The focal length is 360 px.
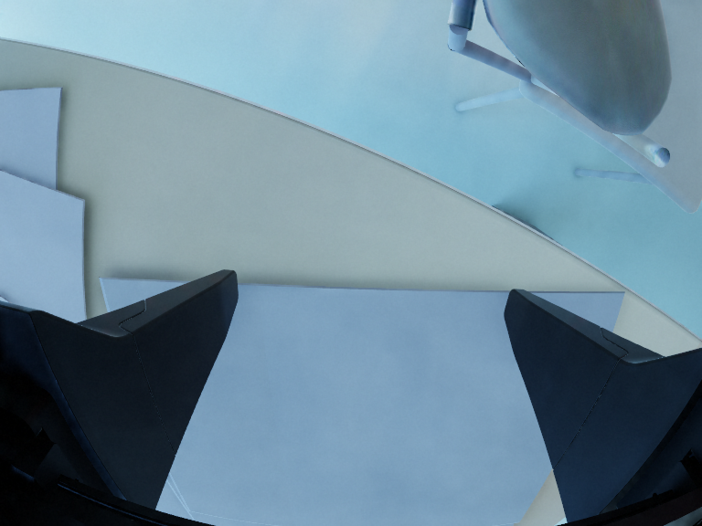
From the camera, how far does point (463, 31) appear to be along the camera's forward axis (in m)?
0.235

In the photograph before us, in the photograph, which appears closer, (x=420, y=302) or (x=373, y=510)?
(x=420, y=302)

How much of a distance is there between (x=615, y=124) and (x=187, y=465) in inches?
15.30

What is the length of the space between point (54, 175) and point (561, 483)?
0.251 m

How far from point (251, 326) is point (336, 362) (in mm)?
44

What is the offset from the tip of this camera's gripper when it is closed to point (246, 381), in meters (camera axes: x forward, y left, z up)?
(0.068, 0.063, -0.052)

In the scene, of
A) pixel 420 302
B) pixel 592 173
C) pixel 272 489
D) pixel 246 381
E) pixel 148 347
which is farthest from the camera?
pixel 592 173

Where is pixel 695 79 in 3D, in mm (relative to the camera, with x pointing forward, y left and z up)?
(334, -540, 288)

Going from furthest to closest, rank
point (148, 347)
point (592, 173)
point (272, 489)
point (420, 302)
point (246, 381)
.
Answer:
point (592, 173), point (272, 489), point (246, 381), point (420, 302), point (148, 347)

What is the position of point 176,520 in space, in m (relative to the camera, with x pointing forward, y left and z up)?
(0.037, 0.024, -0.035)

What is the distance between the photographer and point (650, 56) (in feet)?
0.634

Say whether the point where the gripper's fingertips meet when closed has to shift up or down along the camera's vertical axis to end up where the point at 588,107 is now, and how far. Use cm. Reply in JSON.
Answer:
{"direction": "up", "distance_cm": 11.0}

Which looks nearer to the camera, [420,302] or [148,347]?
[148,347]

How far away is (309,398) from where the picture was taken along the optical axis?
18.2 cm

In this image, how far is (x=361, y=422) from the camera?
7.32 inches

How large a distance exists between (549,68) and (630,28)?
110mm

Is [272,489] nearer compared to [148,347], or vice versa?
[148,347]

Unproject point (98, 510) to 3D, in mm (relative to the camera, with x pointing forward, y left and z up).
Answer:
(34, 36, -35)

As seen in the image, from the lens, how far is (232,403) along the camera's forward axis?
0.609 feet

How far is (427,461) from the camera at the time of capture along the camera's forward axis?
0.645ft

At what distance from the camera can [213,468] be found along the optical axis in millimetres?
209

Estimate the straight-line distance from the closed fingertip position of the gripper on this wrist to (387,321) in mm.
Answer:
55

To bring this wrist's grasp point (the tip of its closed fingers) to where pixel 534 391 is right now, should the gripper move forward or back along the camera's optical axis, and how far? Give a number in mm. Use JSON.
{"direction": "back", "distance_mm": 23}

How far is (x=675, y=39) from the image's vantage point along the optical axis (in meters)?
0.318

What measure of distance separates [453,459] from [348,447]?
6.6 cm

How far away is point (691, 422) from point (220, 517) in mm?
314

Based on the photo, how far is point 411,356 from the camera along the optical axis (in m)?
0.169
